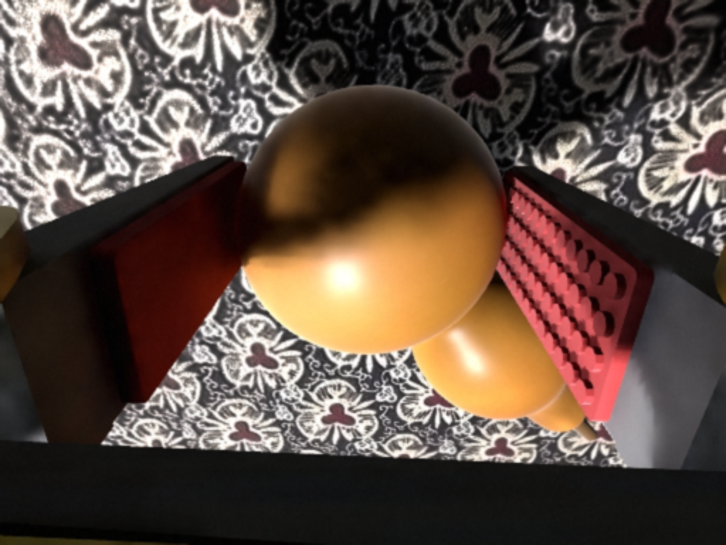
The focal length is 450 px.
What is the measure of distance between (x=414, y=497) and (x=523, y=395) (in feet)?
0.319

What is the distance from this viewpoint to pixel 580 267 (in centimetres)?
6.0

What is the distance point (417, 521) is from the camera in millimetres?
21

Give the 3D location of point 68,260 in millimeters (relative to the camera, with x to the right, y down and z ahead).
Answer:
(-30, -1, 47)

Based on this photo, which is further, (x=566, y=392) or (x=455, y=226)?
(x=566, y=392)

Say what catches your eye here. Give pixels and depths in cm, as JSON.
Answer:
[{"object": "orange-brown gourd", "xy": [338, 182], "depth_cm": 7.2}]

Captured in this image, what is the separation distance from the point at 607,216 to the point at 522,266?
21 millimetres

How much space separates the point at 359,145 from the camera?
7.3 centimetres

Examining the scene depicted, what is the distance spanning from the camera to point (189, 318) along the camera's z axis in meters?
0.071

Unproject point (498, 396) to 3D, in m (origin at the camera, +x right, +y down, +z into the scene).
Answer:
(0.033, 0.030, 0.109)

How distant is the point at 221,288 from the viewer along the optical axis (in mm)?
87

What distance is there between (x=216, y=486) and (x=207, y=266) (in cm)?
6.2

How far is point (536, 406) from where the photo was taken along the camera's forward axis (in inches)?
4.49

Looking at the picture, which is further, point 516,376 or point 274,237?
point 516,376

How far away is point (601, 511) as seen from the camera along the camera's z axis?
0.021 m

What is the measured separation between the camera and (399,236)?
0.235ft
